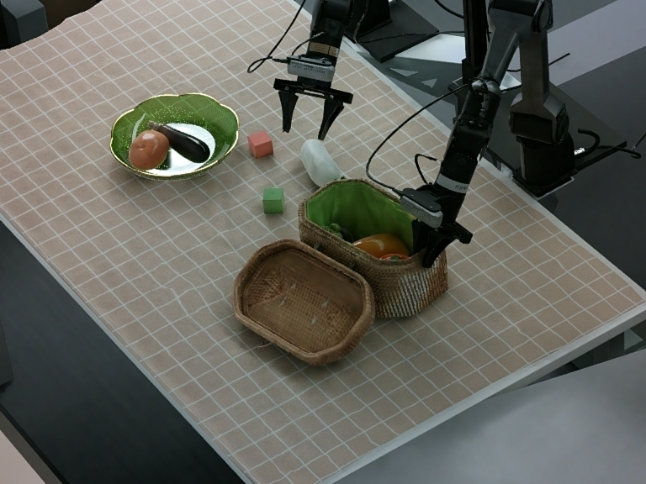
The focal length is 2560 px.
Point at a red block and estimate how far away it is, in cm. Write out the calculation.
Location: (256, 141)
Edges: (256, 132), (264, 157)
Size in pixels = √((264 − 256)² + (157 − 132)²) = 26 px
Actual size ≈ 4.8 cm
Distance from the camera = focal length × actual size ÷ size in pixels = 2560 × 4.8 ÷ 26 = 472.6 cm
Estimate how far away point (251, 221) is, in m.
4.65
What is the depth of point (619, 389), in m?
4.26
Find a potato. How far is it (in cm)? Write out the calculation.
Location: (146, 145)
Edges: (132, 142), (164, 159)
Size in pixels = √((164 − 132)² + (159 − 142)²) = 36 px
Actual size ≈ 6.8 cm
Distance from the camera = focal length × actual size ÷ size in pixels = 2560 × 6.8 ÷ 36 = 483.6 cm
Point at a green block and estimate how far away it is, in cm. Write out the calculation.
Location: (271, 206)
Edges: (273, 188), (273, 214)
Size in pixels = 214 − 188 = 26 px
Actual size ≈ 4.8 cm
Distance from the camera = focal length × actual size ÷ size in pixels = 2560 × 4.8 ÷ 26 = 472.6 cm
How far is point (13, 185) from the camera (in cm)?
478.6
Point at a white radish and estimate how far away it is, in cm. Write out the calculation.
Location: (316, 164)
Edges: (307, 172), (330, 156)
Size in pixels = √((330 − 307)² + (172 − 156)²) = 28 px
Actual size ≈ 5.1 cm
Distance from the camera = focal length × actual size ÷ size in pixels = 2560 × 5.1 ÷ 28 = 466.3 cm
